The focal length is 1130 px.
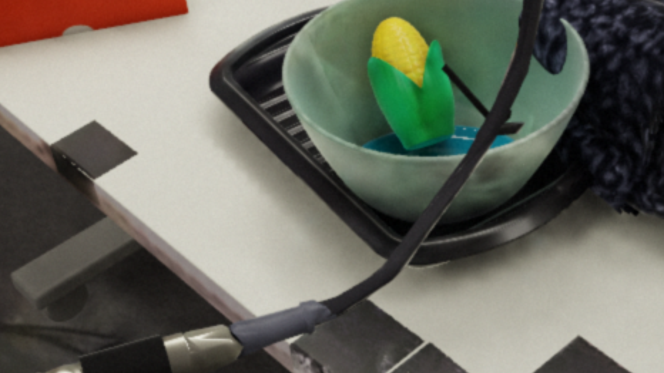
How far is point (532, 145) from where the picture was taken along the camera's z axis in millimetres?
565

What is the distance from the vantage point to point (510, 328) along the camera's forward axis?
0.58 meters

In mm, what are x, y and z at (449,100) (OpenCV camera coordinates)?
(68, -50, 652)

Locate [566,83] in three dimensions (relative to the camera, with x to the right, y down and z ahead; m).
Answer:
(0.131, -0.058, 0.626)

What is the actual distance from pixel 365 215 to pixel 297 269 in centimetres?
5.2

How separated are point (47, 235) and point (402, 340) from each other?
4.338 feet

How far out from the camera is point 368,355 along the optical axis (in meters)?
0.58

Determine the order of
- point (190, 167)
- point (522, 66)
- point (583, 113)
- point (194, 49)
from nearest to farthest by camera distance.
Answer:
point (522, 66), point (583, 113), point (190, 167), point (194, 49)

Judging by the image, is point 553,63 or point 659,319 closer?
point 659,319

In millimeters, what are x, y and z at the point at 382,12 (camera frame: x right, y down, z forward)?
(30, -104, 678)

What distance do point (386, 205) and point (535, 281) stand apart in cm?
9.0

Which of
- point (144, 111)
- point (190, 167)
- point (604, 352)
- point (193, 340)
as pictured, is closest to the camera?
point (193, 340)

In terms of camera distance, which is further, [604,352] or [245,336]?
[604,352]

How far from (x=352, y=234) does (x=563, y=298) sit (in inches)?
4.99

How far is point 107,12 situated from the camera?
82.0 cm

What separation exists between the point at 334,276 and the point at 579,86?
0.553 ft

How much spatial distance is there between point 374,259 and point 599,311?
0.417ft

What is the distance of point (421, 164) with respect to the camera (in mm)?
556

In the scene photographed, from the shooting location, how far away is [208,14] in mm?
831

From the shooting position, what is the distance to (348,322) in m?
0.60

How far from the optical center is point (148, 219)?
0.67 meters

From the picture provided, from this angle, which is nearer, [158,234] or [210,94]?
[158,234]

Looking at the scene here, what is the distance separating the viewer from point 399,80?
0.65 meters
